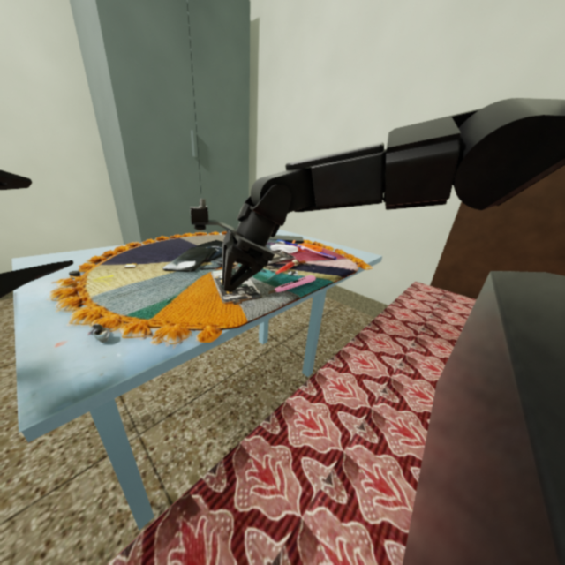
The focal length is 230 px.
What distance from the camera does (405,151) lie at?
28.0cm

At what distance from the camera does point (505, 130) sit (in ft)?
0.757

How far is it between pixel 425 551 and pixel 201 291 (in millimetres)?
392

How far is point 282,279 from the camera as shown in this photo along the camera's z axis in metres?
0.486

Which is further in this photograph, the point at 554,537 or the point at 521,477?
the point at 521,477

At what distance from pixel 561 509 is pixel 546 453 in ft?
0.071

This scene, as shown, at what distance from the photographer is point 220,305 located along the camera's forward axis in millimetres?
369

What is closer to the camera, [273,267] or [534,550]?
[534,550]

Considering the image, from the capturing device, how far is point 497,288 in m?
0.245

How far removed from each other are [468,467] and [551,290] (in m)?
0.235

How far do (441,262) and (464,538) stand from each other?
93.5 cm

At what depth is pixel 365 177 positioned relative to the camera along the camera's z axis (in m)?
0.320

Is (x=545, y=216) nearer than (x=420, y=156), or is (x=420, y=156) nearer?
(x=420, y=156)

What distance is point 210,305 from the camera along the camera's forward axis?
36.9 centimetres

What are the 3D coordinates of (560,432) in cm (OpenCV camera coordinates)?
(11.8, 6.4, 9.6)

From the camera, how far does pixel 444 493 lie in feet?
0.540

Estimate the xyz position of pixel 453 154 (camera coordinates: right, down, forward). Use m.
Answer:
(0.196, -0.147, 0.258)
